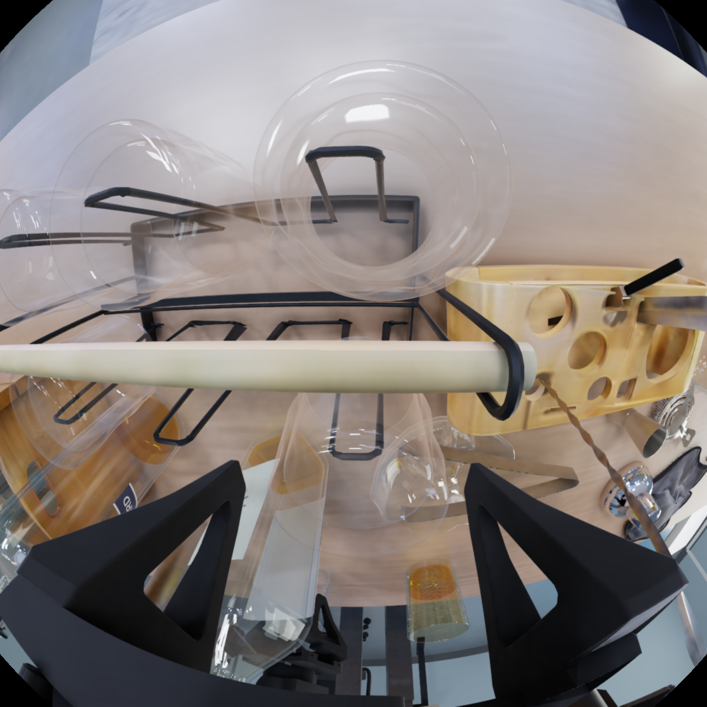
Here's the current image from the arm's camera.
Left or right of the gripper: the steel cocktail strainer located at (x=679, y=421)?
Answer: right
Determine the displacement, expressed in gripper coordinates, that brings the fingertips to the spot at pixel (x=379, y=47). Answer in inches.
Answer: right 0.6, up 9.3, forward 6.6
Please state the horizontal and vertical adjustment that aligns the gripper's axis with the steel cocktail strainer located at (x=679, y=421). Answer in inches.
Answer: right 16.5, down 3.9
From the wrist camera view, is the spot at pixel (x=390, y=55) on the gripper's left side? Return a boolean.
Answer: False
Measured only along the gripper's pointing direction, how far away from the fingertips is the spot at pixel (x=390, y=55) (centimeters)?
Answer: 16.7
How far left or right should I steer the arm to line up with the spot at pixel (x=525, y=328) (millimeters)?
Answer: right 101
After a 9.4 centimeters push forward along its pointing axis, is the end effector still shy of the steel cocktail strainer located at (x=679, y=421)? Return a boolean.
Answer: True
